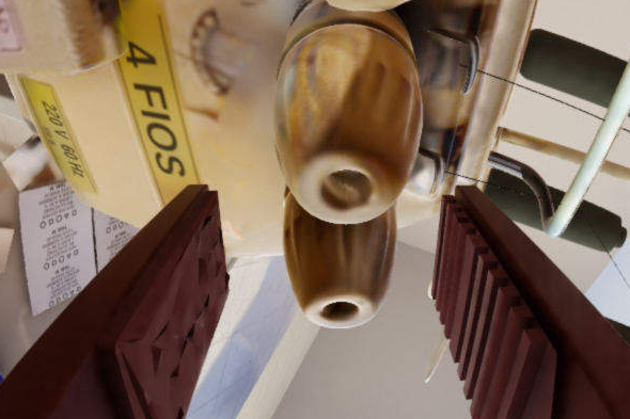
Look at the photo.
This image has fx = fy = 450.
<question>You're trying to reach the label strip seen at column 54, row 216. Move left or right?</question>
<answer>left</answer>
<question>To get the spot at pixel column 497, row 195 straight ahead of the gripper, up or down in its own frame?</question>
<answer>down</answer>
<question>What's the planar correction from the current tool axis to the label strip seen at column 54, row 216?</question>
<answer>left 154mm / down 44mm</answer>
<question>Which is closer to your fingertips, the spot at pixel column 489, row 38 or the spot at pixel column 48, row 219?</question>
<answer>the spot at pixel column 489, row 38</answer>
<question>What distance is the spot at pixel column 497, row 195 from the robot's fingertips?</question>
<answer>384mm</answer>
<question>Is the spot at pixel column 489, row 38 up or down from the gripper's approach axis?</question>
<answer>up</answer>
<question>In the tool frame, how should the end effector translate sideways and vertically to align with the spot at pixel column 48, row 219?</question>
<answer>left 155mm / down 44mm</answer>
